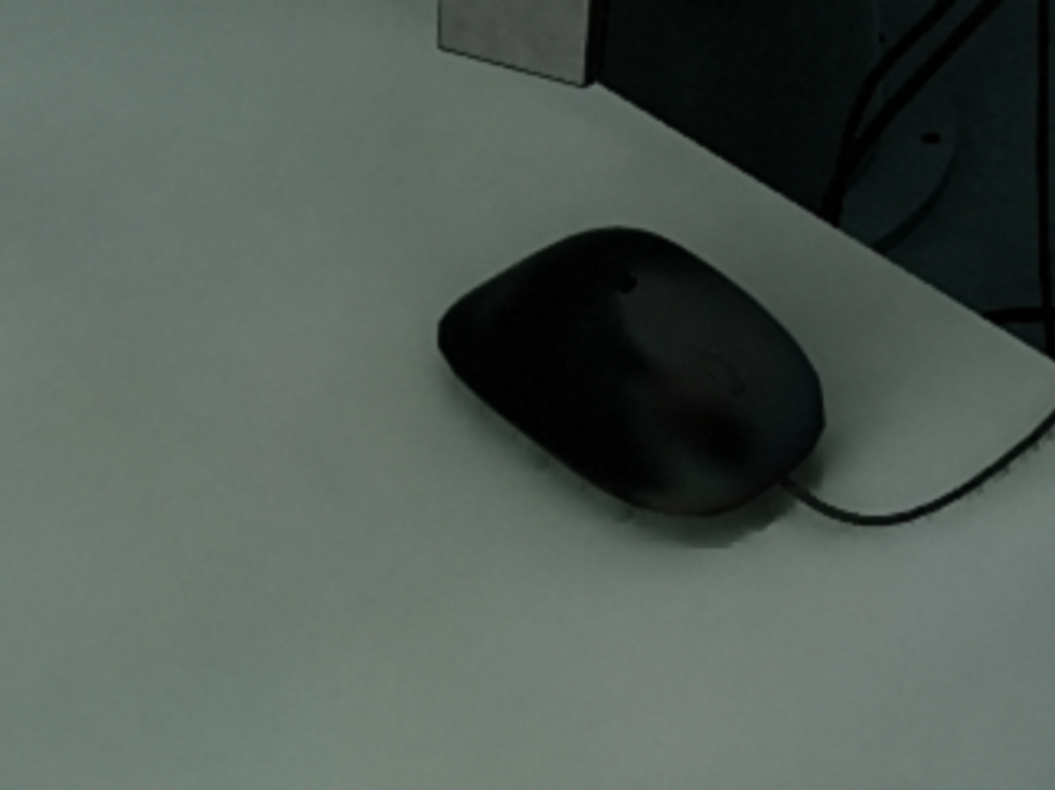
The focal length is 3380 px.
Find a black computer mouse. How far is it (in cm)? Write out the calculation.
Pixel: (622, 331)
Endpoints: (562, 465), (717, 271)
Size in pixels = √((717 − 562)² + (465 − 271)²) = 248 px
Real size ≈ 6.3 cm
Distance = focal length × real size / size in pixels = 3380 × 6.3 / 248 = 85.9 cm
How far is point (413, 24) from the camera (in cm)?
100.0
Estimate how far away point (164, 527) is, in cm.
84.7
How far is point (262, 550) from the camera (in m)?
0.837
